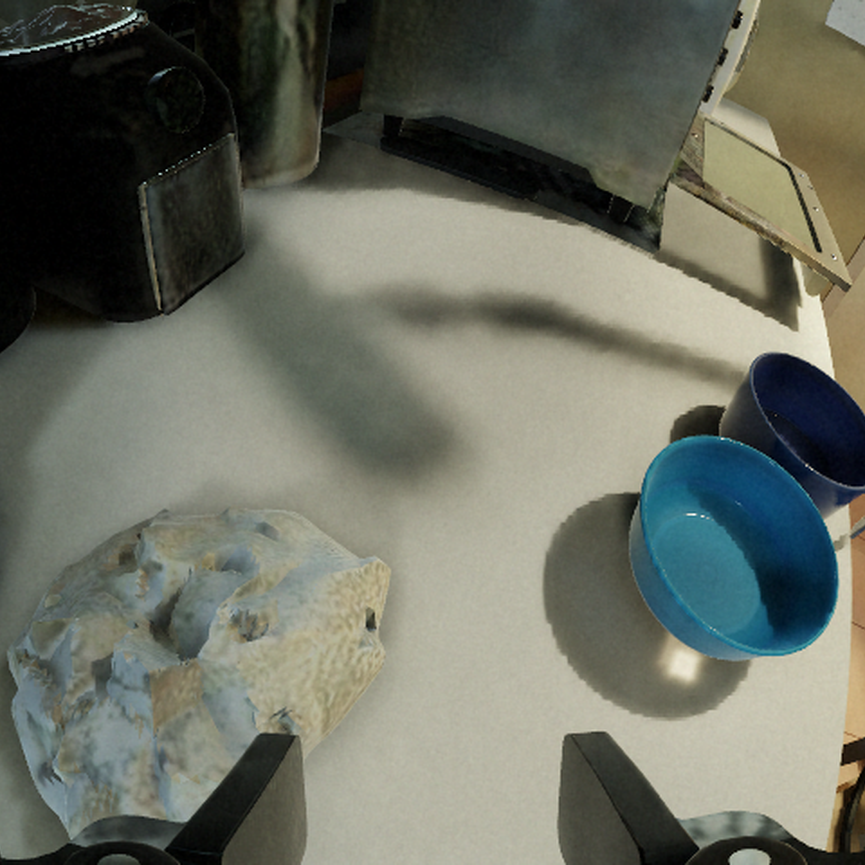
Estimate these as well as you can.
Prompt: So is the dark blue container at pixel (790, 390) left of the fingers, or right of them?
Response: Right.

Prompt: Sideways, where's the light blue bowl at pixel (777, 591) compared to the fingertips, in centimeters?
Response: 18.1 cm to the right.

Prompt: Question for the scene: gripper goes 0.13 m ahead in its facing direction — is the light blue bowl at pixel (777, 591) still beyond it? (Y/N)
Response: Y.

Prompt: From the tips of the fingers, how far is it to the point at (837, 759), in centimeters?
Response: 26.4 cm.

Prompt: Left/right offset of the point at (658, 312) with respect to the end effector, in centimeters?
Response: 17.2 cm to the right.

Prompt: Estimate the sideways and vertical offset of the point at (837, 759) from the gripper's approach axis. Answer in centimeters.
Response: 20.4 cm to the right / 9.3 cm down.

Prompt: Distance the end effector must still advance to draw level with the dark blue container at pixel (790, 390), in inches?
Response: 9.8 in.

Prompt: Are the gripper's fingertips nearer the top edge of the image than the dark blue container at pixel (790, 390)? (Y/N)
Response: N.

